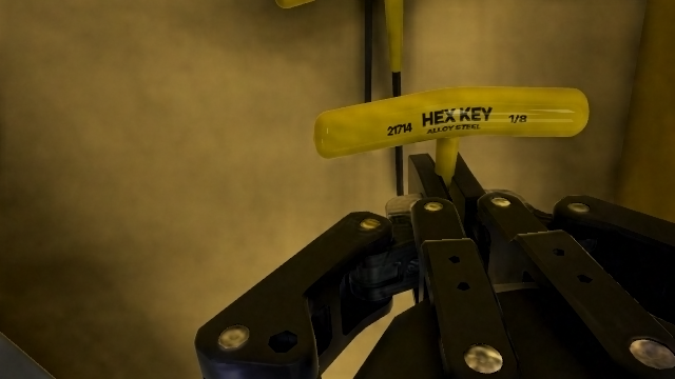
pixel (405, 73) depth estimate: 19.1 cm
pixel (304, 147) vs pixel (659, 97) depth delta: 4.5 cm
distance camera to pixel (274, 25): 18.1 cm
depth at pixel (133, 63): 19.3 cm
